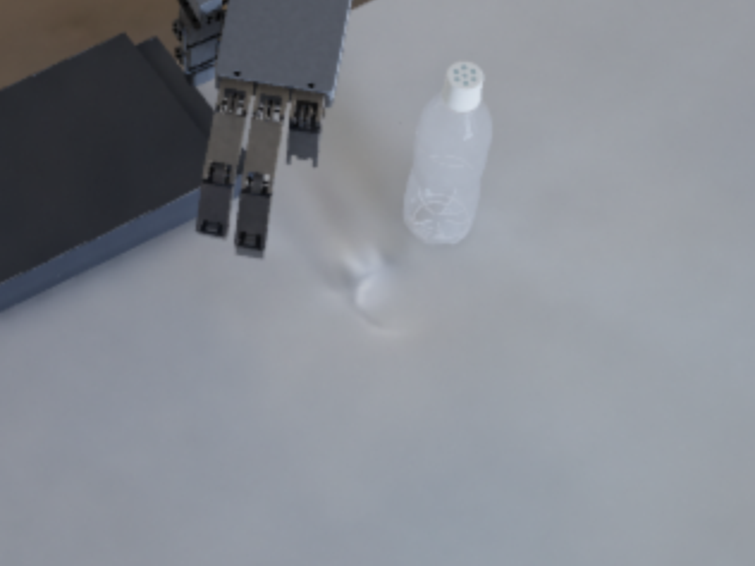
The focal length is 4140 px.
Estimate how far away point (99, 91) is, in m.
3.60
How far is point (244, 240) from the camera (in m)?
3.29
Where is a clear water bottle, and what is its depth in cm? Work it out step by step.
Pixel: (438, 192)
Endpoints: (413, 163), (482, 176)
Size in the image = √((482 − 413)² + (176 − 163)²) = 70 px
True size ≈ 5.9 cm
Distance = focal length × true size / size in the image = 4140 × 5.9 / 70 = 348.9 cm
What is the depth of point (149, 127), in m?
3.58
